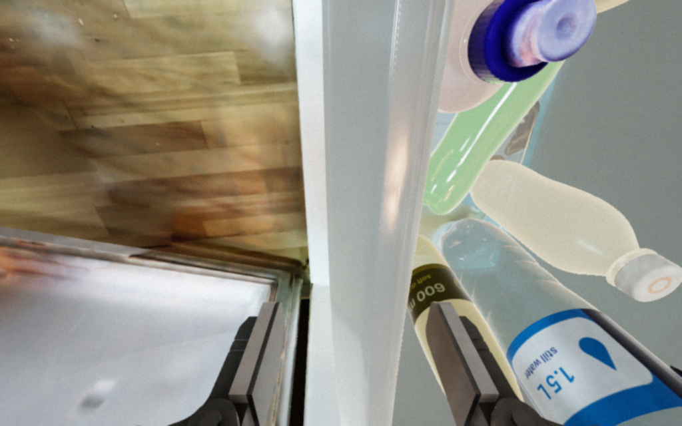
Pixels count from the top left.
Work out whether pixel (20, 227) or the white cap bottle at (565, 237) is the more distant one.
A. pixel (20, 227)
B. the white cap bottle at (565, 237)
A.

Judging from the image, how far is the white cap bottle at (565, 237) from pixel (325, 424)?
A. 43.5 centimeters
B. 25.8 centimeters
B.

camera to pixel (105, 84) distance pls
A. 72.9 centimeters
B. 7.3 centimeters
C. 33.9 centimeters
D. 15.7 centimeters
C.

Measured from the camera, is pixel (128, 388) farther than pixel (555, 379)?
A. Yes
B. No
A.

